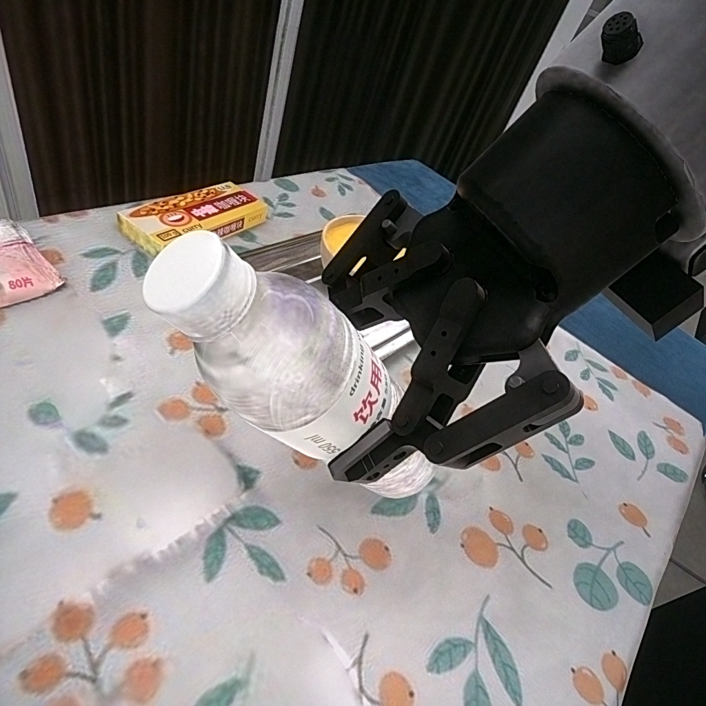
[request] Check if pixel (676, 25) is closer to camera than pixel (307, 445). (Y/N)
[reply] Y
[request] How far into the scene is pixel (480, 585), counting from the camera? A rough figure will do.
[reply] 0.31 meters
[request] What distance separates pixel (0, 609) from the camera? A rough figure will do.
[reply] 0.23 meters
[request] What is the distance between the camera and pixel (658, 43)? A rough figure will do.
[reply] 0.14 meters
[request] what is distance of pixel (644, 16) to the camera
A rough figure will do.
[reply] 0.14 meters
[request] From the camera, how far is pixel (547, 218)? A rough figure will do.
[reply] 0.16 meters
